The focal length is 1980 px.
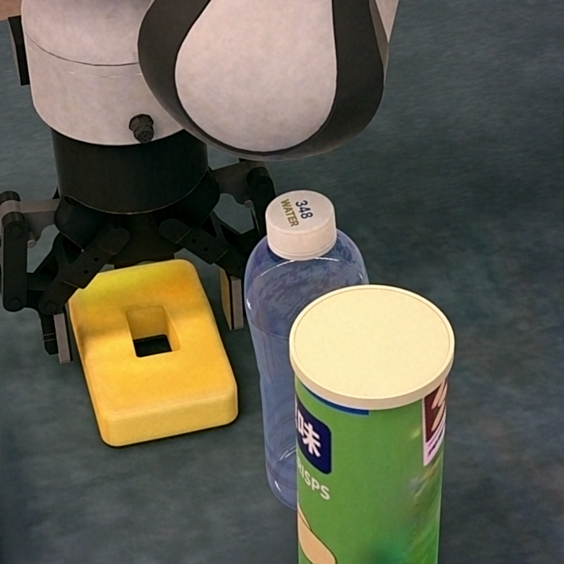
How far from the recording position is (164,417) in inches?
40.03

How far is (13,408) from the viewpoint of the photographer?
1048mm

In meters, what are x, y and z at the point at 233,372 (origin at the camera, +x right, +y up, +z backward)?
(-0.026, -0.049, -1.065)

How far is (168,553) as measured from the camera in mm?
972

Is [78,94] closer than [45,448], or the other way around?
[78,94]

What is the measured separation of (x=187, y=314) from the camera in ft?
3.486

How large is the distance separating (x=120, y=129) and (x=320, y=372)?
0.168 metres

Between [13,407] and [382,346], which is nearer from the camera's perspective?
[382,346]

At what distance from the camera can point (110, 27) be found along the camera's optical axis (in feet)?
2.867

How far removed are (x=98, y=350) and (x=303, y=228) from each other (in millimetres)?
203

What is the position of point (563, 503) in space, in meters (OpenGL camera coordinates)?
(0.141, -0.111, -0.991)

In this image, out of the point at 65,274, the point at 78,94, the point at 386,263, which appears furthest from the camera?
the point at 386,263

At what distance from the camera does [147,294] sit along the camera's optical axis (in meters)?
1.075

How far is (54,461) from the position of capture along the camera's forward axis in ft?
3.344

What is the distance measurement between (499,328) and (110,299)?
0.213 meters

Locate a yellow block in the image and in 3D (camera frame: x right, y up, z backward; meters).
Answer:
(190, 387), at (-0.047, -0.054, -1.021)

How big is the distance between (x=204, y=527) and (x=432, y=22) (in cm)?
45.6

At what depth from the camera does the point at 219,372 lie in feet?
3.375
